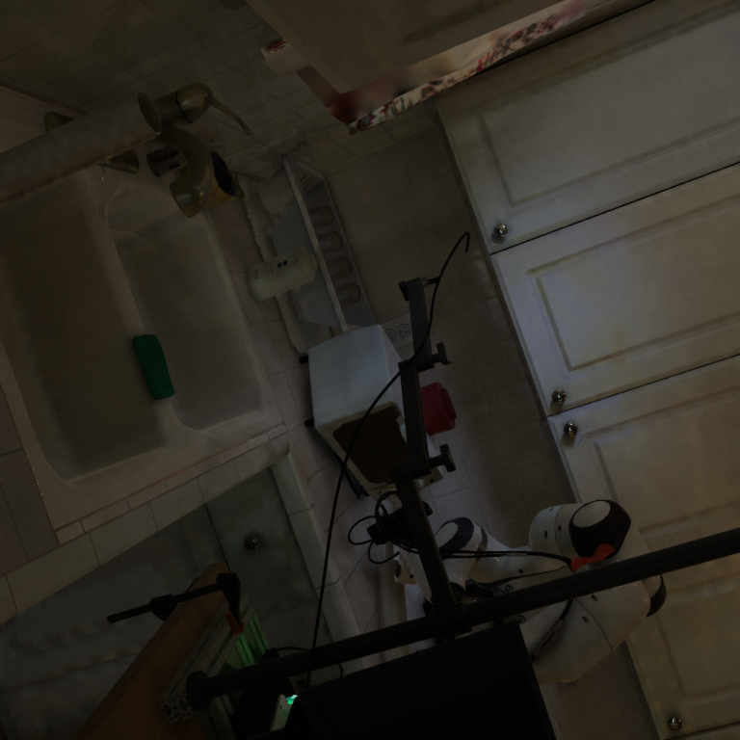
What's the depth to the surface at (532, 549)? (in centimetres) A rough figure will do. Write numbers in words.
One hundred sixty-five centimetres
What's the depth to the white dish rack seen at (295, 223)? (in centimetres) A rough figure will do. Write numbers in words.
Two hundred two centimetres
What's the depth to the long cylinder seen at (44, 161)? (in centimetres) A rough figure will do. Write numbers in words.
Eighty-four centimetres
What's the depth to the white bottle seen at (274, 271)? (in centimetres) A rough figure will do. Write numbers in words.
One hundred eighty-three centimetres
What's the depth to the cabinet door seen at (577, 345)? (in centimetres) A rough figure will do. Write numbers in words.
One hundred ninety-two centimetres
